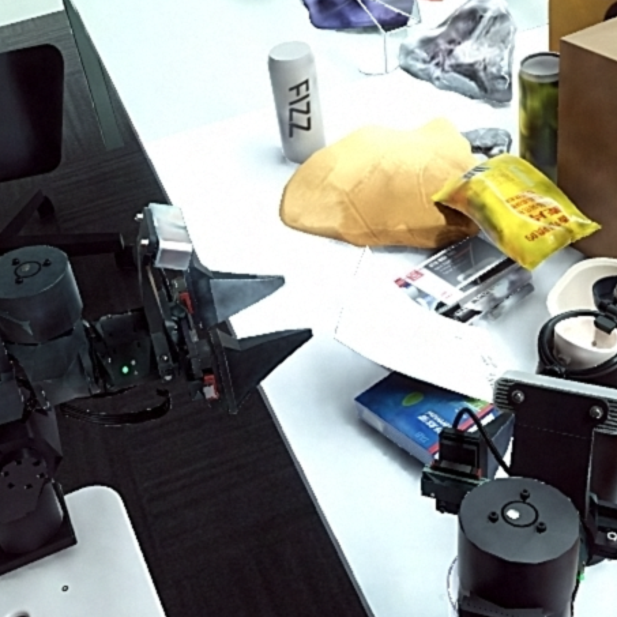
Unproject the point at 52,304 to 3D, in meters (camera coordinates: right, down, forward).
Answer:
(-0.176, -0.003, 0.686)

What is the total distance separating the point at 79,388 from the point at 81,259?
5.777 ft

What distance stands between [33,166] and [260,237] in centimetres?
92.8

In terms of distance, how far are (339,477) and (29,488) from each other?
0.848ft

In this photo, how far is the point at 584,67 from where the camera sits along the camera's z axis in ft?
2.966

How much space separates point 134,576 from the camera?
80.5cm

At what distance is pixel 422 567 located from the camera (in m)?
0.784

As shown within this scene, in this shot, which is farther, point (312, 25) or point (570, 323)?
point (312, 25)

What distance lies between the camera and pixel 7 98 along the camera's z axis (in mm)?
2049

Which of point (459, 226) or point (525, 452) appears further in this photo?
point (459, 226)

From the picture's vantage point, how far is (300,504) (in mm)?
1791

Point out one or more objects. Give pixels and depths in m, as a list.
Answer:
- yellow snack bag (522, 219): 0.955 m
- chair (19, 100): 2.037 m
- flat sheet (469, 358): 0.909 m
- crumpled gray bag (459, 51): 1.349 m
- white can (307, 123): 1.208 m

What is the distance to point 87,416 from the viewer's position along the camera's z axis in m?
0.771

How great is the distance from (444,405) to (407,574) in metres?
0.158

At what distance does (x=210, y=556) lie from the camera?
5.682 feet

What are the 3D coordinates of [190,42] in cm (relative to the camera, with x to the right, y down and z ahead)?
(-18.7, -42.0, 155.9)

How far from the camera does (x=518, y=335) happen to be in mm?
964

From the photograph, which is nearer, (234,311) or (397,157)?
(234,311)
